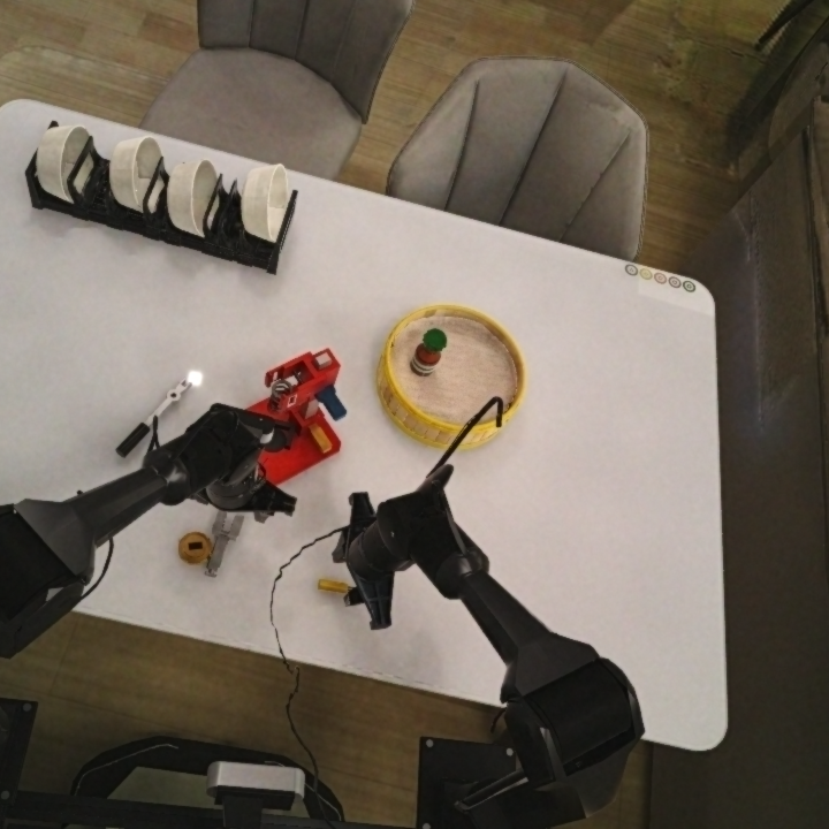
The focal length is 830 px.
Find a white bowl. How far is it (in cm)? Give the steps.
Location: (264, 204)
Endpoints: (264, 167), (264, 239)
Size in the image = 239 − 167 = 72 px
Real size ≈ 10.3 cm
Depth = focal length × real size ÷ size in the image = 830 × 10.3 ÷ 72 = 118.7 cm
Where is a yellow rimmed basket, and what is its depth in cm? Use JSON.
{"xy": [433, 438], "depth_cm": 119.7}
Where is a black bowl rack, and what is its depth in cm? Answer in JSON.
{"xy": [225, 230], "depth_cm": 128.7}
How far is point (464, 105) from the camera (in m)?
1.432
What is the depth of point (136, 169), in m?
1.297
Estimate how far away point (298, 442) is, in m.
1.170
